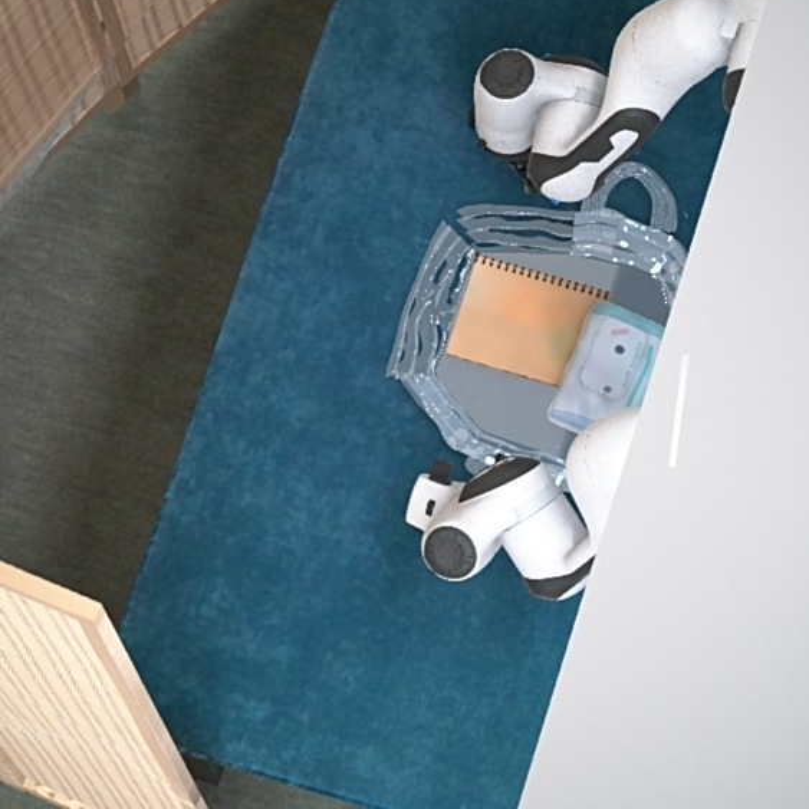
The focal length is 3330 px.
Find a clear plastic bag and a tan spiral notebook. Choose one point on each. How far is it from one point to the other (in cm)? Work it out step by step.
Clear plastic bag: pixel (525, 428), depth ≈ 445.4 cm
Tan spiral notebook: pixel (493, 311), depth ≈ 449.7 cm
Difference across the image ≈ 16.4 cm
Depth difference = 449.7 − 445.4 = 4.3 cm
Distance = √(difference across the image² + depth difference²) = √(16.4² + 4.3²) = 17.0 cm
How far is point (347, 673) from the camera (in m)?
4.358
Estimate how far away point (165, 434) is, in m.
5.245
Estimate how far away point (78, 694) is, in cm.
397.6
